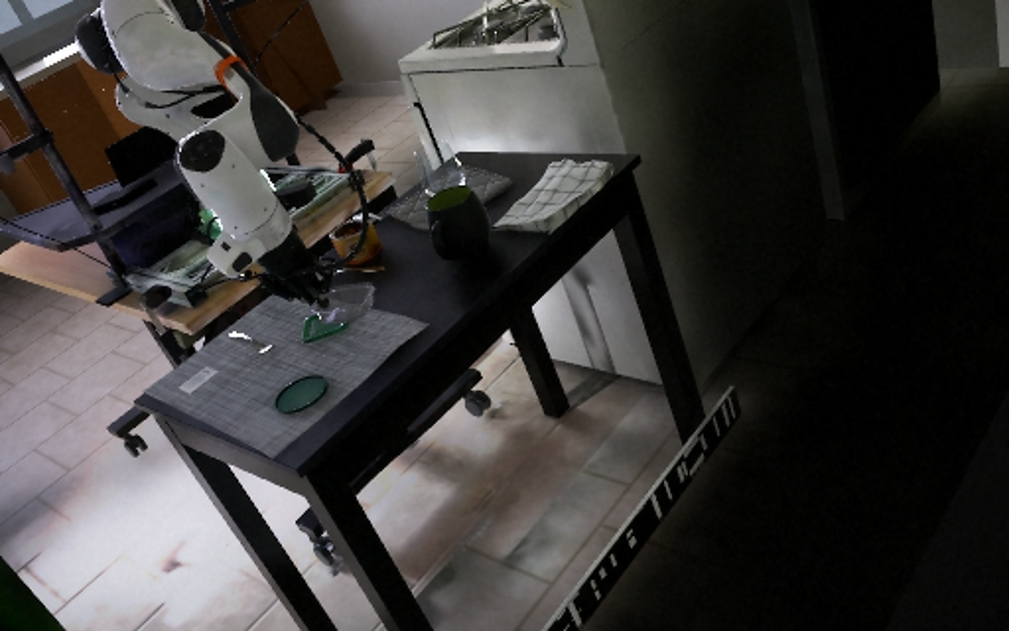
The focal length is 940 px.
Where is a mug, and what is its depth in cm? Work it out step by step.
Position in the image: (464, 206)
Edges: (450, 187), (467, 258)
Size in pixels = sqrt((467 - 450)**2 + (258 - 187)**2) = 73 px
True size ~ 13.6 cm
Distance = focal length * true size / size in pixels = 940 * 13.6 / 73 = 175.1 cm
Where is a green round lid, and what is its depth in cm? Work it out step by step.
Position in the image: (306, 389)
Edges: (275, 407), (327, 381)
Size in pixels = sqrt((327 - 275)**2 + (407 - 381)**2) = 58 px
True size ~ 8.8 cm
Distance = focal length * true size / size in pixels = 940 * 8.8 / 58 = 142.6 cm
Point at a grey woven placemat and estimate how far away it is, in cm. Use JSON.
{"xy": [198, 387], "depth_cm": 161.0}
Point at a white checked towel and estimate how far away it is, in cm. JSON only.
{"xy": [572, 178], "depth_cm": 175.1}
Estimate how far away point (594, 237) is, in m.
1.755
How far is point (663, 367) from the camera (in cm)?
204.0
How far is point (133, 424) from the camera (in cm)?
295.3
